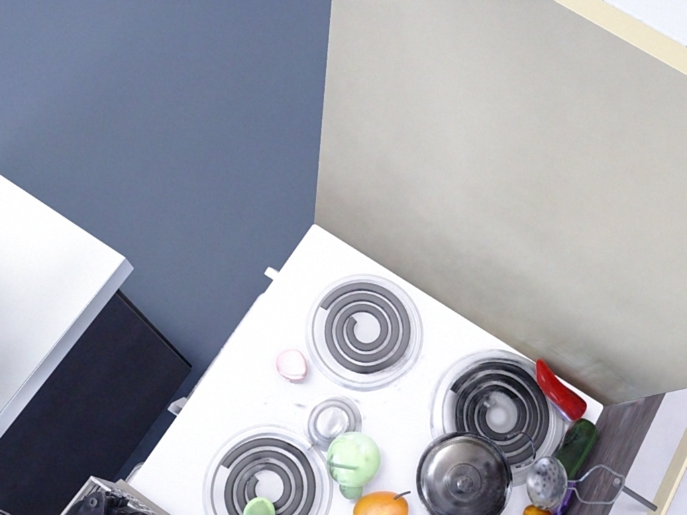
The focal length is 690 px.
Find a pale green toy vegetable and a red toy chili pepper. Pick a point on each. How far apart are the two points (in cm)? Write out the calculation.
Pale green toy vegetable: at (345, 463), depth ≈ 65.6 cm
Red toy chili pepper: at (559, 394), depth ≈ 70.4 cm
Difference in the image plane ≈ 22.7 cm
Depth difference = 70.4 − 65.6 = 4.8 cm
Straight-line distance = √(difference in the image plane² + depth difference²) = √(22.7² + 4.8²) = 23.2 cm
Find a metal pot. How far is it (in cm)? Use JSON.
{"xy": [508, 467], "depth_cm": 65.9}
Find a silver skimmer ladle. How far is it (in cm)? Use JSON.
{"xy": [551, 475], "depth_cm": 66.0}
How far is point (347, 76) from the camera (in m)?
0.475
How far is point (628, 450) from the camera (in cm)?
62.0
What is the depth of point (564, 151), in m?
0.408
